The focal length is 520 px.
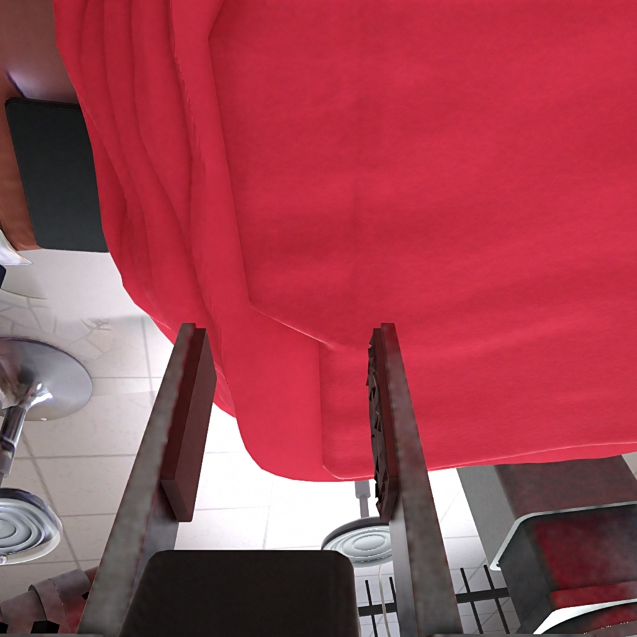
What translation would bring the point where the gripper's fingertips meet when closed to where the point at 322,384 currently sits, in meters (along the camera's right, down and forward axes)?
(0.010, 0.020, 0.093)

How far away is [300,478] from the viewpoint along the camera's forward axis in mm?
293

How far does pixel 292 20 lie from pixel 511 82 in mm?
63

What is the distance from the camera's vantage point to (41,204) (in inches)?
17.93

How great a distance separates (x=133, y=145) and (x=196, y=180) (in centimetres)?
2.8

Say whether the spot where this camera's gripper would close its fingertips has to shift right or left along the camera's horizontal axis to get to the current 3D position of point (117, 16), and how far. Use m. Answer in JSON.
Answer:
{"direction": "left", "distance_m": 0.049}

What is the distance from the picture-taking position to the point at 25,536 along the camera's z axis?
1.320 meters

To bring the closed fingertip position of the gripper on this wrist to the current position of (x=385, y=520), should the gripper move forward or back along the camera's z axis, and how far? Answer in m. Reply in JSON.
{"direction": "back", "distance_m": 0.024}

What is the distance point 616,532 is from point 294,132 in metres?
0.530

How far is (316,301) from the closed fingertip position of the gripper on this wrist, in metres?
0.055

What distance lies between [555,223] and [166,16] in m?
0.137

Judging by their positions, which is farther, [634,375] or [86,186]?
[86,186]

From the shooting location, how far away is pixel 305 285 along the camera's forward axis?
0.189m

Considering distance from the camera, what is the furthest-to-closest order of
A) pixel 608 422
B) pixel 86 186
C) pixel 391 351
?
1. pixel 86 186
2. pixel 608 422
3. pixel 391 351

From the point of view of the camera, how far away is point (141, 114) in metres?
0.161

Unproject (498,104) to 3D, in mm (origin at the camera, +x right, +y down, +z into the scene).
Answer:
(52, -61, 150)

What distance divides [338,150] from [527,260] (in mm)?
85

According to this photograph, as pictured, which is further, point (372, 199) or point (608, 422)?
point (608, 422)

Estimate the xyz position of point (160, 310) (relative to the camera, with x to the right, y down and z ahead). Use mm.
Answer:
(-69, -4, 231)

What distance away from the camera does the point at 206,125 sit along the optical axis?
152 mm

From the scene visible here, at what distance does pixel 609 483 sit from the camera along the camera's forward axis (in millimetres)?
533

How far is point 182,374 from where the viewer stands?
4.86 inches

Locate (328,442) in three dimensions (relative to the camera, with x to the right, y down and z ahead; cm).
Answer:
(0.5, 6.3, 26.4)

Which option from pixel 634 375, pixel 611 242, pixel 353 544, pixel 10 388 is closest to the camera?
pixel 611 242

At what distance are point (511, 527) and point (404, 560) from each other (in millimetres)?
496

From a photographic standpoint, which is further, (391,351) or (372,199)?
(372,199)

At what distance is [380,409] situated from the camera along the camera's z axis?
4.64 inches
